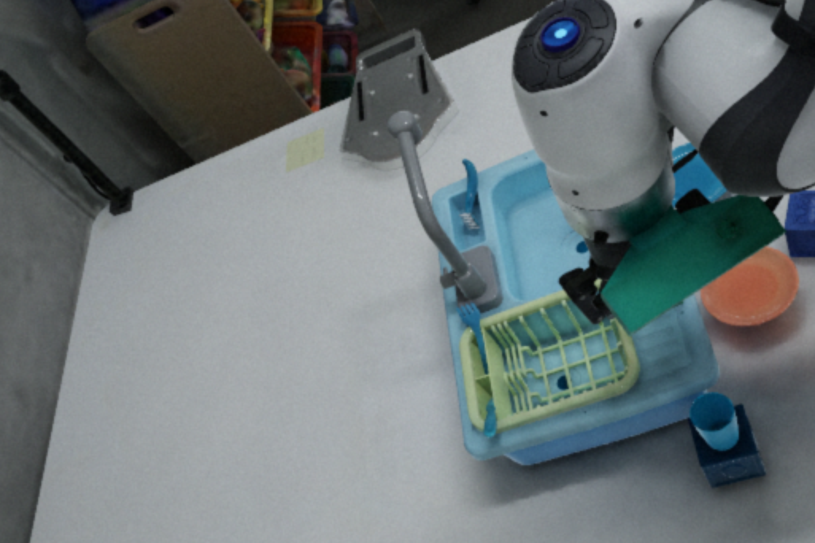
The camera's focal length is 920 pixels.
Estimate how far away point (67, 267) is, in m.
1.558
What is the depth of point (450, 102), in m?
1.379
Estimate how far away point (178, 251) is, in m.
1.504
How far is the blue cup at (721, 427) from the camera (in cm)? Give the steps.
Actual size: about 5.7 cm
Opposite edges: (700, 395), (733, 445)
Apparent size = sqrt((733 - 700)^2 + (445 - 395)^2) = 60 px
Distance = focal length * actual size / apparent size = 920 * 5.7 / 60 = 87.4 cm
